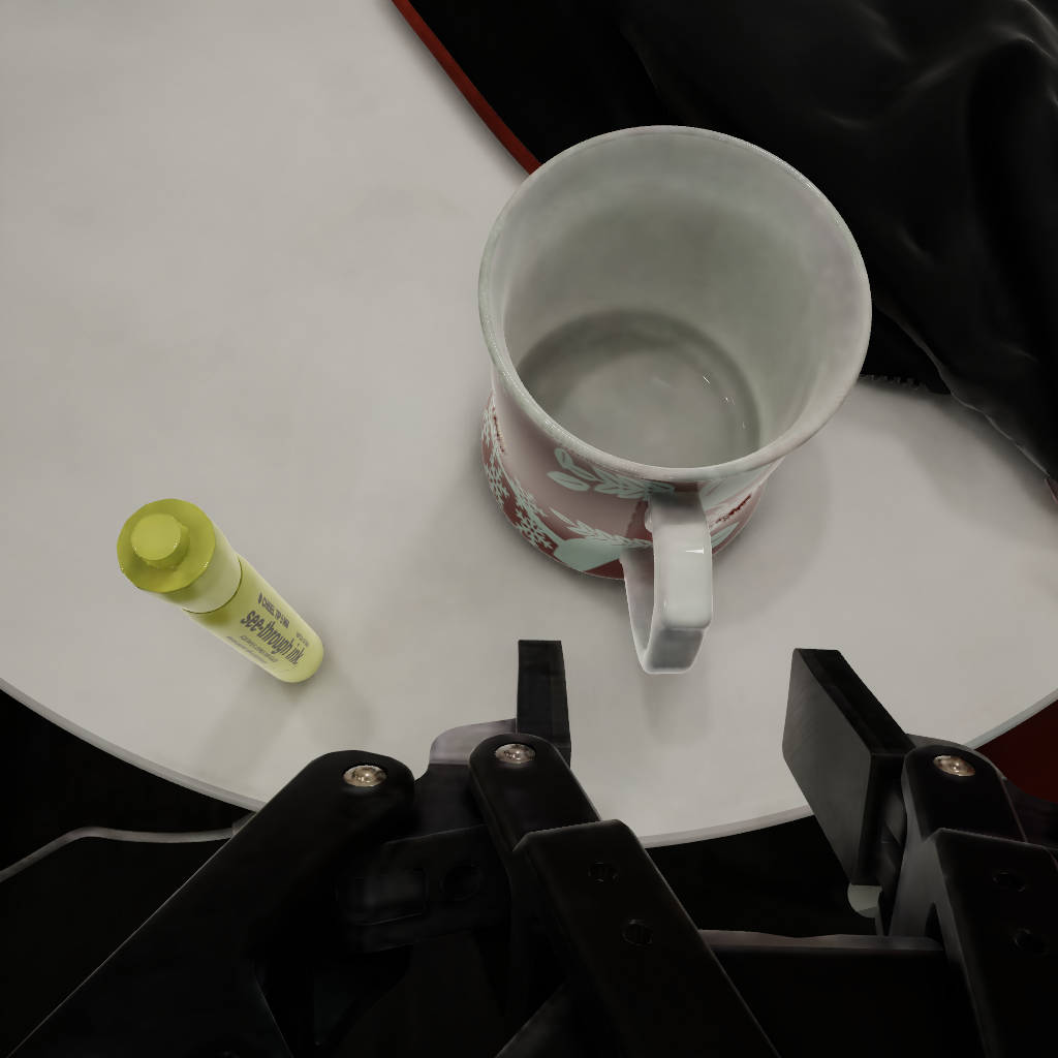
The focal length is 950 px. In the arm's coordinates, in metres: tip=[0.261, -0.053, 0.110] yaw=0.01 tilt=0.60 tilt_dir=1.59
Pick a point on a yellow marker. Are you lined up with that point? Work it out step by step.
Yellow marker: pixel (262, 614)
Where the gripper would land if lowered vertically: (602, 746)
Error right in the image ≈ -0.085 m
Error up in the image ≈ 0.022 m
Image right, in the arm's axes = (cos(yaw), sin(yaw)) = (cos(0.01), sin(0.01)) = (1.000, 0.010)
Image up, in the arm's axes = (-sin(yaw), cos(yaw)) = (-0.010, 1.000)
Move = error right · image right + error up · image up = -0.085 · (1.000, 0.010) + 0.022 · (-0.010, 1.000) = (-0.085, 0.021) m
Target = tip + move = (0.261, -0.053) + (-0.085, 0.021) = (0.176, -0.032) m
Length of the move = √((-0.085)² + 0.021²) = 0.088 m
Lined up (within 0.02 m)? 0.088 ≥ 0.02, so no
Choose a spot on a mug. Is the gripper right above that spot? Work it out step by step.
Mug: pixel (714, 361)
Where the gripper would land if lowered vertically: (602, 746)
Error right in the image ≈ 0.035 m
Error up in the image ≈ 0.123 m
Image right, in the arm's axes = (cos(yaw), sin(yaw)) = (cos(0.01), sin(0.01)) = (1.000, 0.010)
Image up, in the arm's axes = (-sin(yaw), cos(yaw)) = (-0.010, 1.000)
Move = error right · image right + error up · image up = 0.035 · (1.000, 0.010) + 0.123 · (-0.010, 1.000) = (0.034, 0.123) m
Target = tip + move = (0.261, -0.053) + (0.034, 0.123) = (0.295, 0.070) m
Length of the move = √(0.034² + 0.123²) = 0.128 m
Lined up (within 0.02 m)? 0.128 ≥ 0.02, so no
